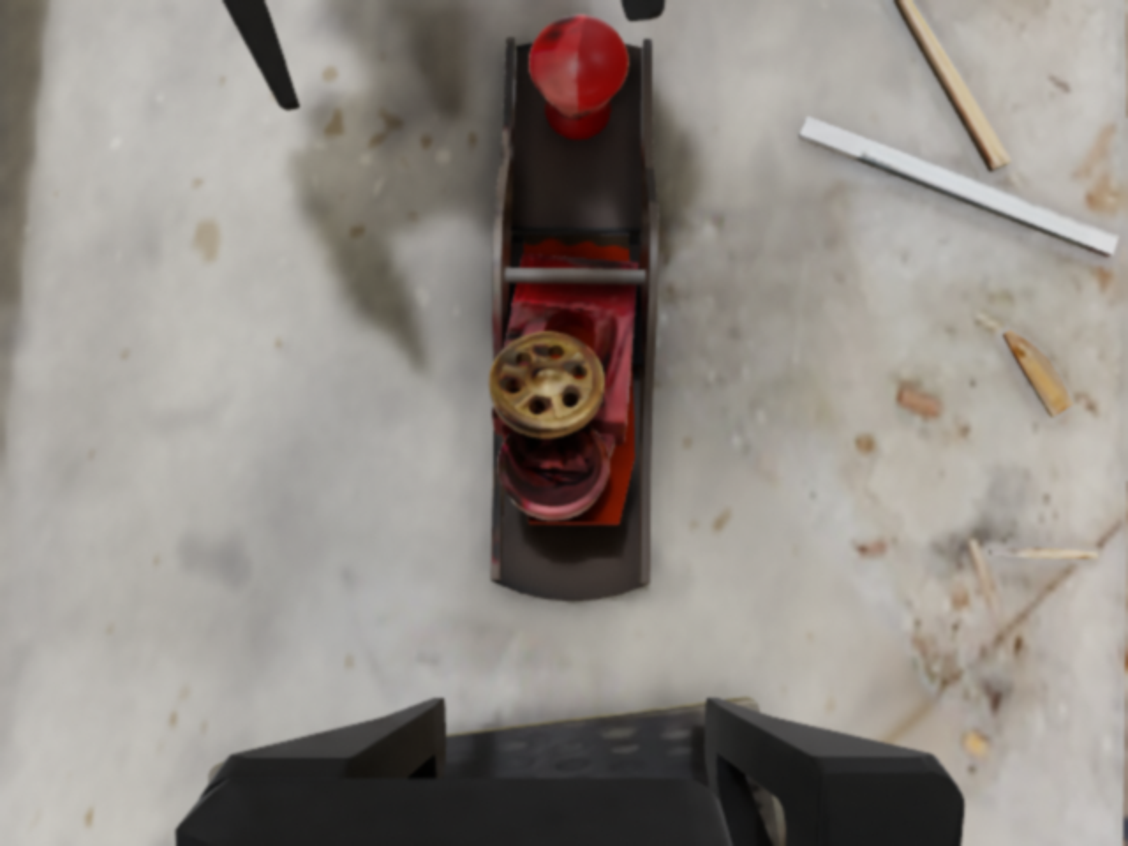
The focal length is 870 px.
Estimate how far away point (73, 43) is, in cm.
30.3
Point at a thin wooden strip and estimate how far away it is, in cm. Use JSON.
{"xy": [964, 110], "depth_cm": 29.3}
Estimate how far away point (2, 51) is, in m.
0.302
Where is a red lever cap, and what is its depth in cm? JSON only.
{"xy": [573, 420], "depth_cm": 21.6}
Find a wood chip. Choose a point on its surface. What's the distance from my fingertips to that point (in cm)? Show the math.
Where the fingertips would meet: pixel (575, 726), depth ≈ 19.7 cm
Wood chip: pixel (1042, 386), depth ≈ 27.9 cm
Ahead = object depth − fingertip depth = 27.9 − 19.7 = 8.2 cm
Right of the fingertips ≈ 15.1 cm
Down from the fingertips ≈ -8.0 cm
Distance = √(ahead² + right² + down²) = √(8.2² + 15.1² + (-8.0)²) = 19.0 cm
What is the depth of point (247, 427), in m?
0.281
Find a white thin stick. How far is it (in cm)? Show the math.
Pixel: (942, 177)
Edge pixels: (801, 126), (1115, 248)
Size in the image = √((1115 − 801)² + (248 − 126)²) = 337 px
True size ≈ 10.9 cm
Distance from the camera = focal length × true size / size in the image = 870 × 10.9 / 337 = 28.1 cm
